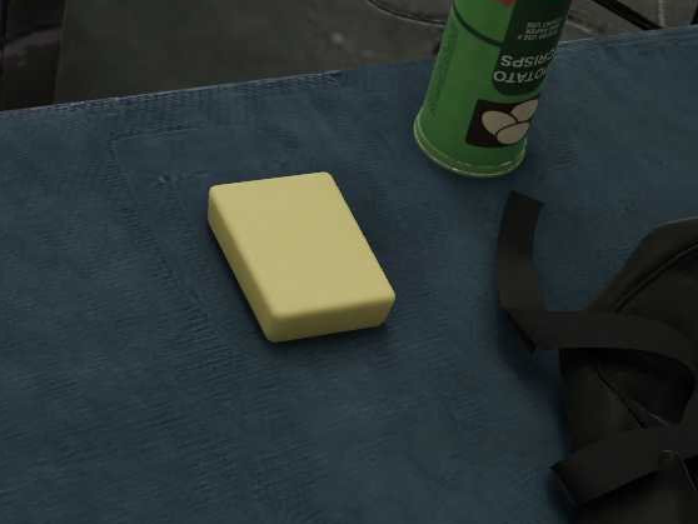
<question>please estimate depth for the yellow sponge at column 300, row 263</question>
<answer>103.8 cm</answer>
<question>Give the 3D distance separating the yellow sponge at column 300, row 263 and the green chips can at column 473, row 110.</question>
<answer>16.1 cm</answer>
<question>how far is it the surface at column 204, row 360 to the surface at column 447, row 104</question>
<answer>23.5 cm</answer>
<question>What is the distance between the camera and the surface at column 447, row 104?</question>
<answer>113.5 cm</answer>
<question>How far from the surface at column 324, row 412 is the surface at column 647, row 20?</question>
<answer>157.7 cm</answer>
